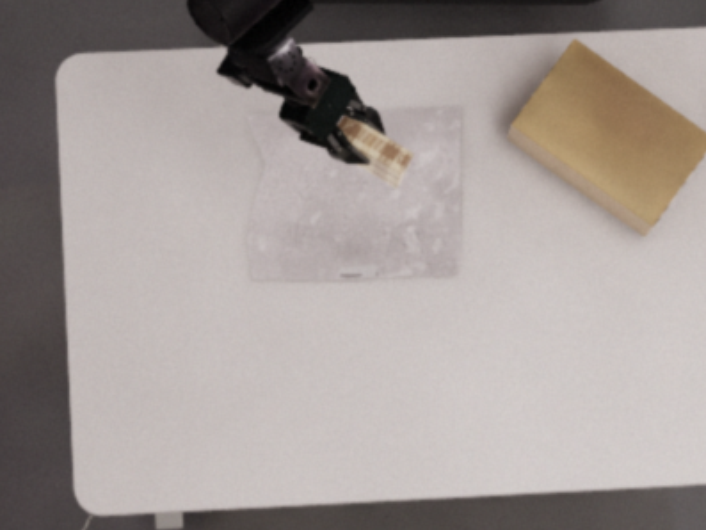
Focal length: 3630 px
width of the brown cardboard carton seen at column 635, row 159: 22 centimetres
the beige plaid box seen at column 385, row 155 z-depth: 446 centimetres
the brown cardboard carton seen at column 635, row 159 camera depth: 461 centimetres
